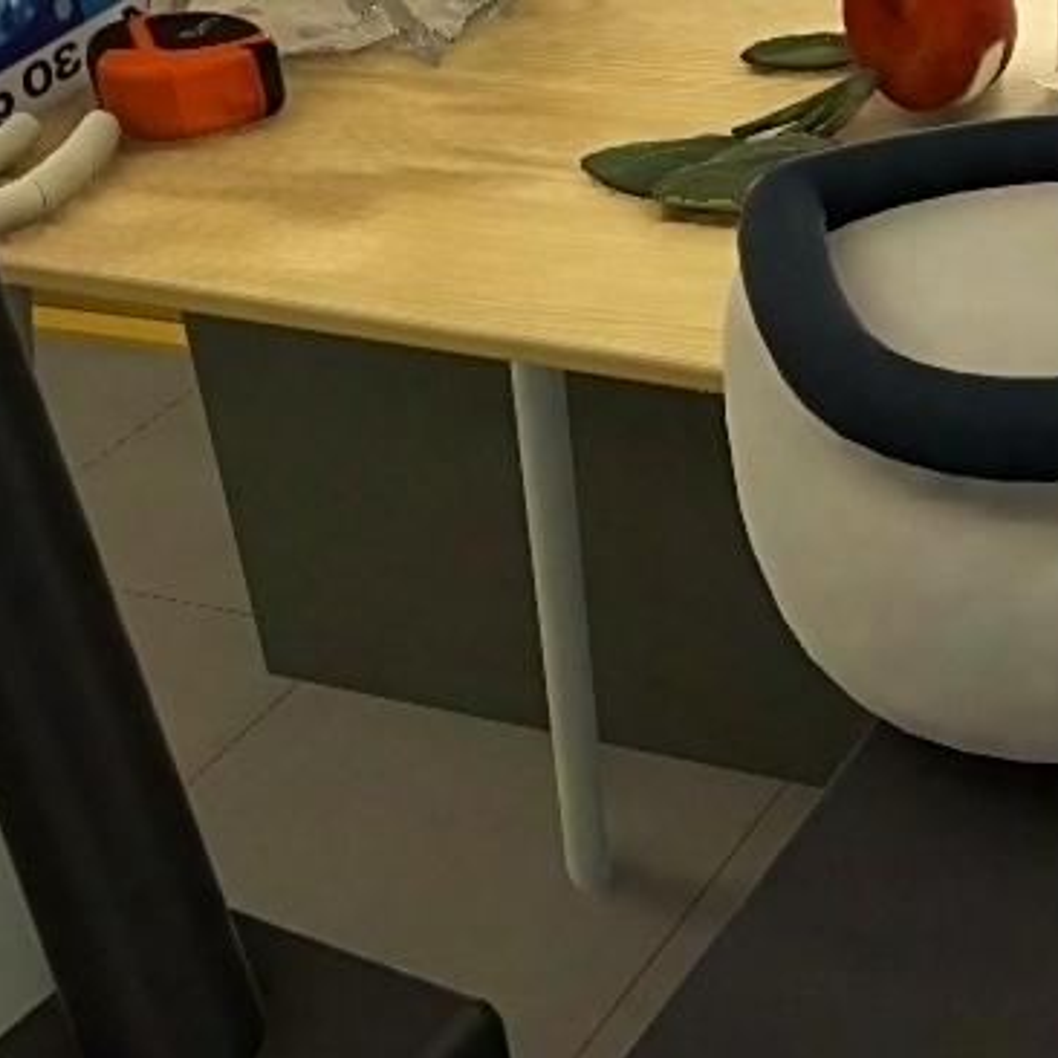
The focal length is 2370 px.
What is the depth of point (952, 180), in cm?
49.2
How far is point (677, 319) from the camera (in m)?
0.857
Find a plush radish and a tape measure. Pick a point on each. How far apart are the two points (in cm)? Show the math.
Plush radish: at (935, 59), depth ≈ 96.7 cm
Tape measure: at (177, 70), depth ≈ 106.0 cm
Offset in the image plane ≈ 32.7 cm
Depth offset = 106.0 - 96.7 = 9.3 cm
Distance = sqrt(offset in the image plane^2 + depth offset^2) = sqrt(32.7^2 + 9.3^2) = 34.0 cm
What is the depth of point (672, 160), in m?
0.975
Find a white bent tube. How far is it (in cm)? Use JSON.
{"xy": [10, 206], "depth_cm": 99.7}
